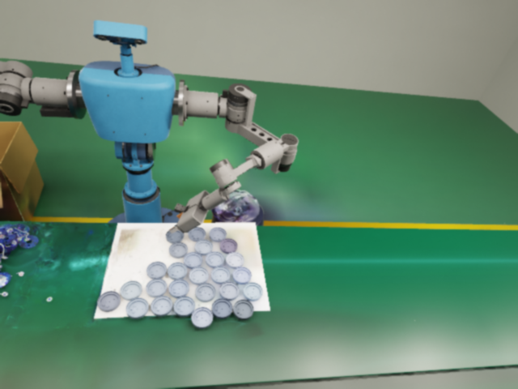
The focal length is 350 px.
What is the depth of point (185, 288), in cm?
111.2
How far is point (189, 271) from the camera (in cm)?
116.6
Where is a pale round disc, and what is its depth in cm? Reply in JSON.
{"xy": [166, 305], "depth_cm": 105.7}
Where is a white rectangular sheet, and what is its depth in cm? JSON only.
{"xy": [128, 248], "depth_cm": 119.9}
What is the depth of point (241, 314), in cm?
107.0
